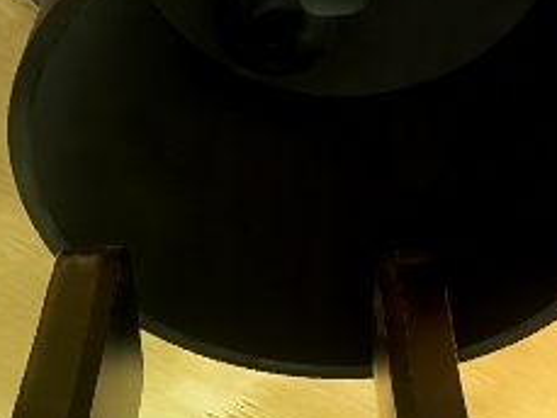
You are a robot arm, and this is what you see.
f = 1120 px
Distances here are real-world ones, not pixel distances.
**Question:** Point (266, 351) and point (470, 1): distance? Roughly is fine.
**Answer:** 7 centimeters

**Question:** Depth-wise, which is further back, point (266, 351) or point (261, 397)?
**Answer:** Point (261, 397)

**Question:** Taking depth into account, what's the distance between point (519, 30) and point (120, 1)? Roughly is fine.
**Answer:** 7 centimeters

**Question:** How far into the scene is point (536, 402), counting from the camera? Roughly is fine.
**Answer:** 27 centimeters

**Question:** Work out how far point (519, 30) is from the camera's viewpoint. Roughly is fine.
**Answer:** 19 centimeters

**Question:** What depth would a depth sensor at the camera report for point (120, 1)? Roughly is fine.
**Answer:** 18 centimeters

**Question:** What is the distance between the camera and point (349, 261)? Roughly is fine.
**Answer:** 18 centimeters

